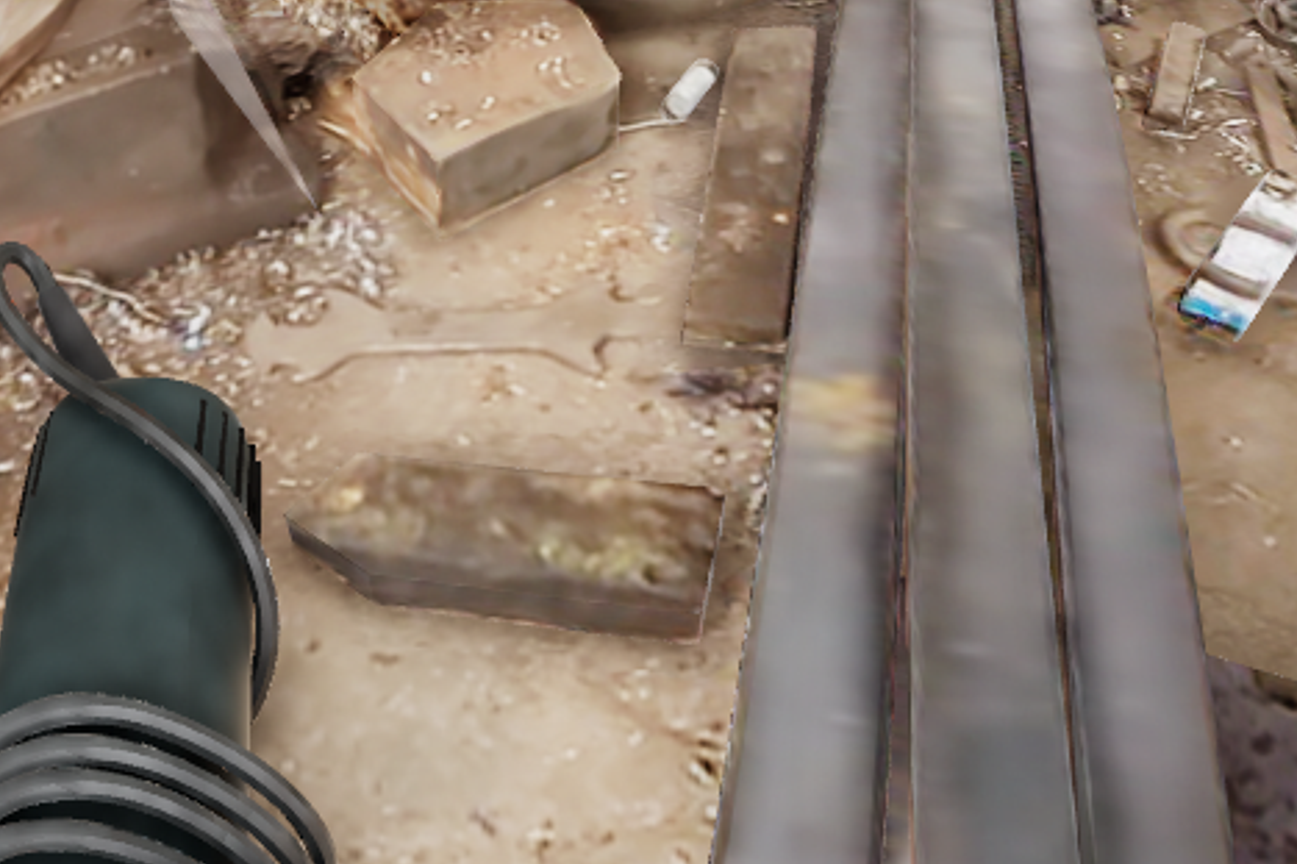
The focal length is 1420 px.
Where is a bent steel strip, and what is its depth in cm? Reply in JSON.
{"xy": [1117, 548], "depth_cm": 26.6}
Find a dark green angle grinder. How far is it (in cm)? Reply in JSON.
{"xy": [123, 751], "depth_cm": 25.5}
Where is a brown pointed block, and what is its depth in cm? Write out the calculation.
Pixel: (387, 548)
Edge pixels: (286, 524), (713, 566)
Apparent size = √((713 − 286)² + (566 − 524)²) = 429 px
Physical size ≈ 12.0 cm
Distance = focal length × physical size ÷ apparent size = 1420 × 12.0 ÷ 429 = 39.7 cm
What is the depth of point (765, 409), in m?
0.446
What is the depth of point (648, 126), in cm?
54.7
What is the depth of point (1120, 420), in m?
0.293
